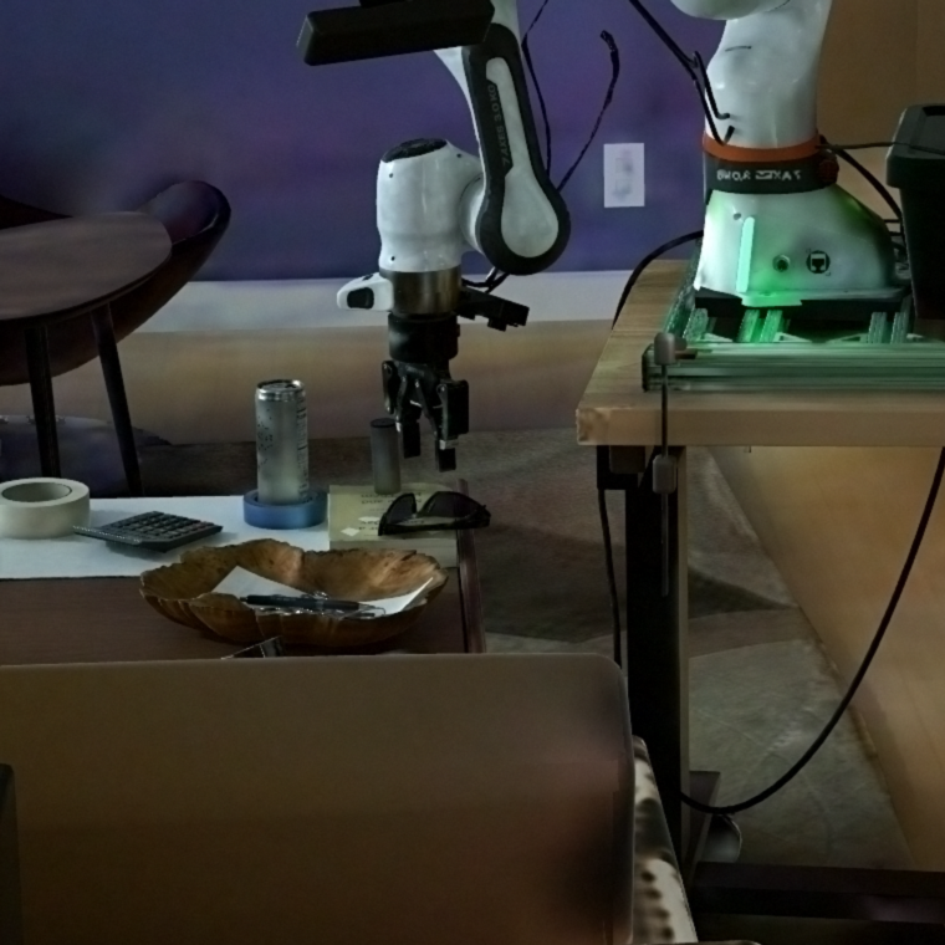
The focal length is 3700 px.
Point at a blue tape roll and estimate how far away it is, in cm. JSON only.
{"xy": [271, 519], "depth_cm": 412.4}
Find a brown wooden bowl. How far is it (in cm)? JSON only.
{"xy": [371, 576], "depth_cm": 386.4}
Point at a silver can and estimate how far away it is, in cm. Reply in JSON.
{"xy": [284, 461], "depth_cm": 412.7}
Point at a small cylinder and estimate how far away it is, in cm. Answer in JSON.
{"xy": [382, 463], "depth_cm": 412.8}
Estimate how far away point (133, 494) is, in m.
5.339
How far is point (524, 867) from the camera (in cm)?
233.5
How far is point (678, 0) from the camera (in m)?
3.570
